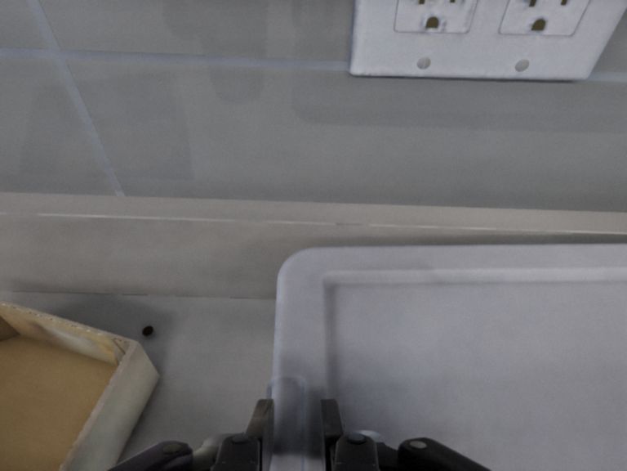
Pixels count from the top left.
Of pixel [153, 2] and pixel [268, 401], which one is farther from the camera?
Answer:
pixel [153, 2]
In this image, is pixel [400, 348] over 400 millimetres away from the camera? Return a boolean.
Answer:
false
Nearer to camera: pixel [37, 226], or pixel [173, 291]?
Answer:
pixel [37, 226]
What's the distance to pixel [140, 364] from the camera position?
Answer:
301 millimetres
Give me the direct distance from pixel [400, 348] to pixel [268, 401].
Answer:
69 millimetres
